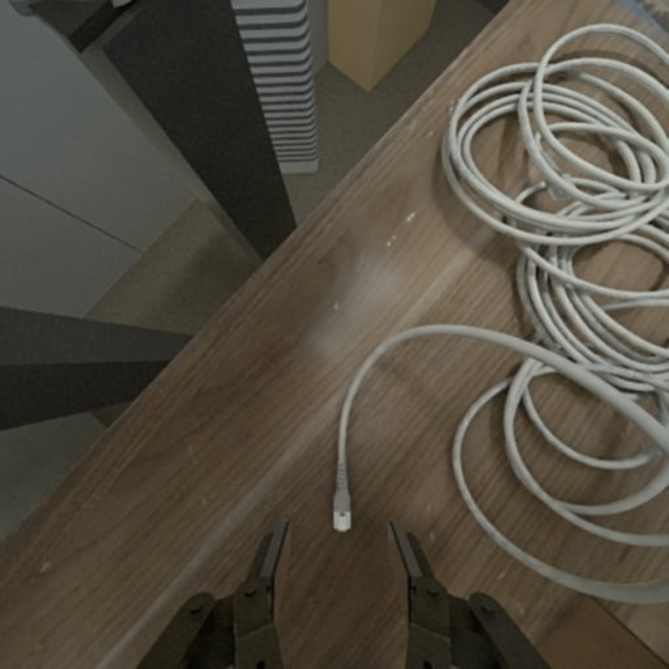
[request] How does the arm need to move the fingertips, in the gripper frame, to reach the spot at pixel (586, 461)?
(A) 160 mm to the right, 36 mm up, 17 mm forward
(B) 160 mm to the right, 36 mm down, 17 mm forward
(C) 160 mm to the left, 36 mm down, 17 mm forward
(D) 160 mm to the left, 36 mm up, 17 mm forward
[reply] A
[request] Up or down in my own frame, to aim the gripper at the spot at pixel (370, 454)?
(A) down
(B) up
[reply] B
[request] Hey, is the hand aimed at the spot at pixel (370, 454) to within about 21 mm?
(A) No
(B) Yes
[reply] A
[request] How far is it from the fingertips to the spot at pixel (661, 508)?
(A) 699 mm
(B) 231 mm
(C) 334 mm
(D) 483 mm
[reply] B
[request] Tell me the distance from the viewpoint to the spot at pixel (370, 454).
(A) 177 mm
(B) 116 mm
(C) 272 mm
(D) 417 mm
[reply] A
